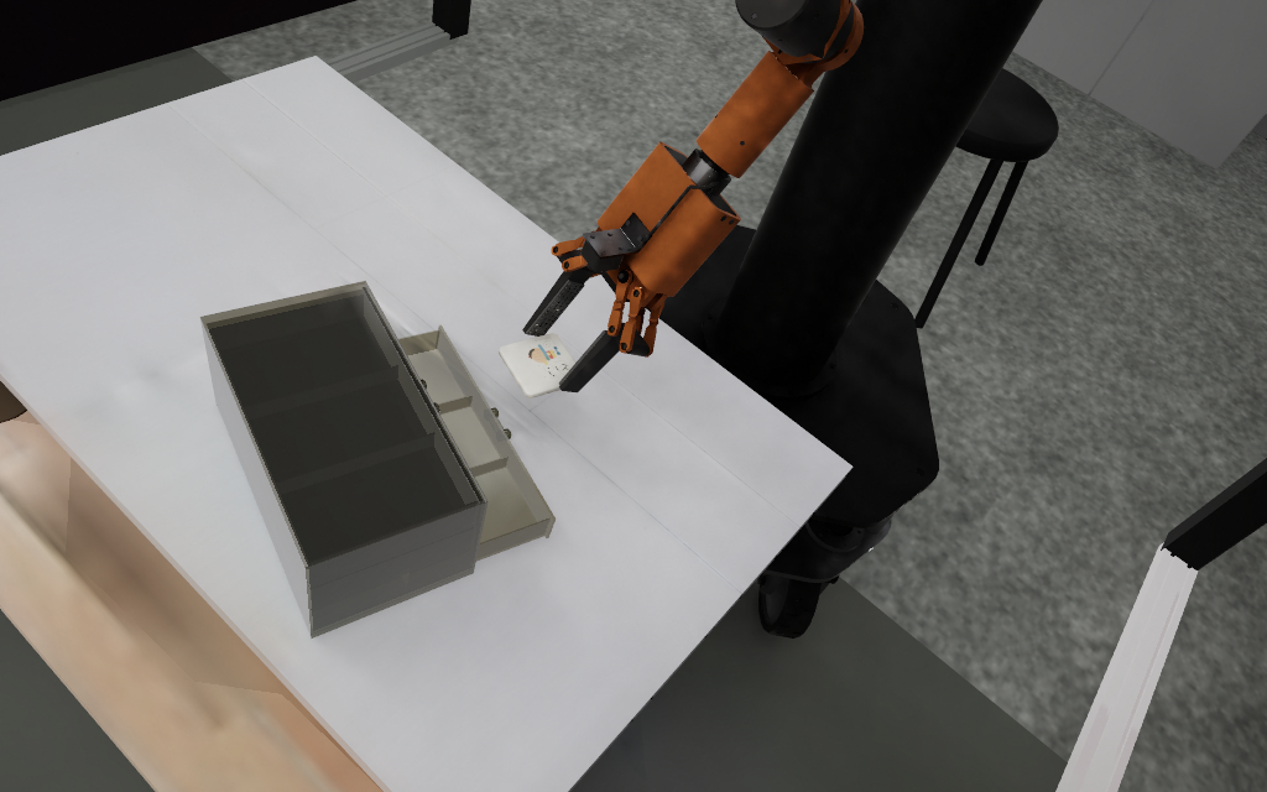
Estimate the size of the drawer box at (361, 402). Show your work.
True span ≈ 25.1 cm
Endpoints: (316, 291), (436, 587)
Apparent span = sqrt((436 - 316)^2 + (587 - 291)^2) = 319 px
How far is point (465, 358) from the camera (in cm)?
84.3
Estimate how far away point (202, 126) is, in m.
0.96
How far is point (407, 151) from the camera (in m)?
1.01
